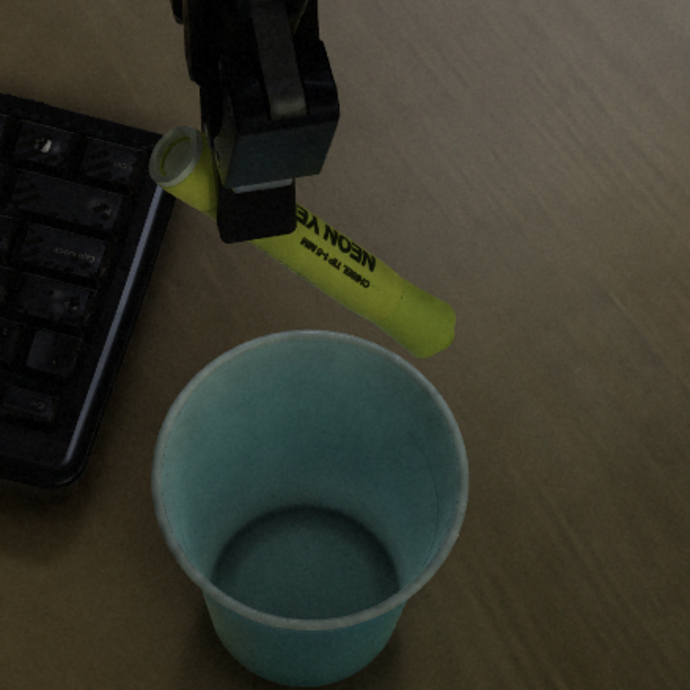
Camera distance of the spot at pixel (640, 51)? Tell me briefly.
The depth is 131cm.
Which object lies further away from the lens, the highlighter at (330, 260) or the blue cup at (278, 527)? Tell me briefly.
the blue cup
I'm wondering how far the highlighter at (330, 260) is from the blue cup at (278, 527). Tell me briefly.
Somewhere around 21cm.
I'd like the distance from the camera to the spot at pixel (181, 27). Tell me briefly.
About 131cm from the camera.
From the camera, how far is the spot at pixel (659, 568)? Tell me briefly.
The camera is 124cm from the spot at pixel (659, 568).
